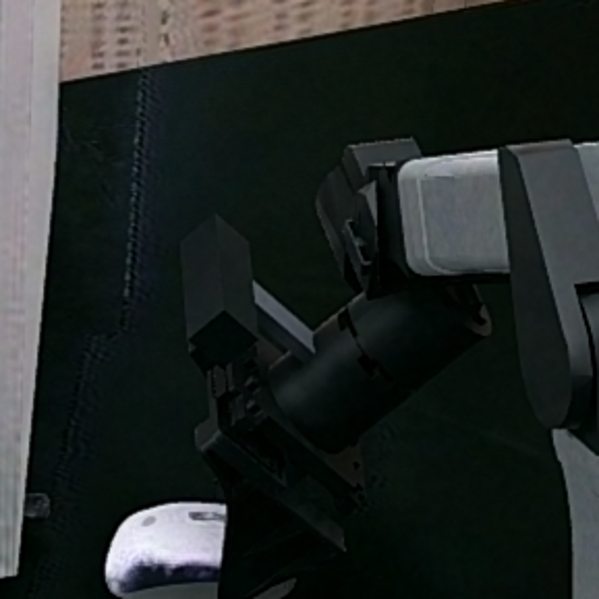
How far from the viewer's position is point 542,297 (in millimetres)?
1570

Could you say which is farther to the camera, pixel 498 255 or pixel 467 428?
pixel 467 428

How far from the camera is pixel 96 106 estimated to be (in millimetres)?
2363

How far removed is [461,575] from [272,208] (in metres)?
0.36

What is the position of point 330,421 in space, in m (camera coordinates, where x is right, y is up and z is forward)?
(0.016, -0.062, 1.872)

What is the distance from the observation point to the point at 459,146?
7.730 feet

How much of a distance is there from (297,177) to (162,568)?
0.46 m

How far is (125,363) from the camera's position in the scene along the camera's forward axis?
7.041ft

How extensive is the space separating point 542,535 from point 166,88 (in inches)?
19.14

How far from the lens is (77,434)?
6.857ft

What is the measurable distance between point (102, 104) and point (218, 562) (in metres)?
0.52

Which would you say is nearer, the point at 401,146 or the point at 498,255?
the point at 498,255

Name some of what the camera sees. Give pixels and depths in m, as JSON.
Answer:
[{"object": "white computer mouse", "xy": [177, 552], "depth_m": 1.921}]

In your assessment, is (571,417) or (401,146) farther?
(401,146)

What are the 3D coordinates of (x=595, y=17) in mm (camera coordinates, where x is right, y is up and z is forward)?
(200, 190, 2495)

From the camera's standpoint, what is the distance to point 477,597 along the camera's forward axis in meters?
2.00

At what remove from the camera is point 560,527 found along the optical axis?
2052mm

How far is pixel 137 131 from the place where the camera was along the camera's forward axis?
234.3 centimetres
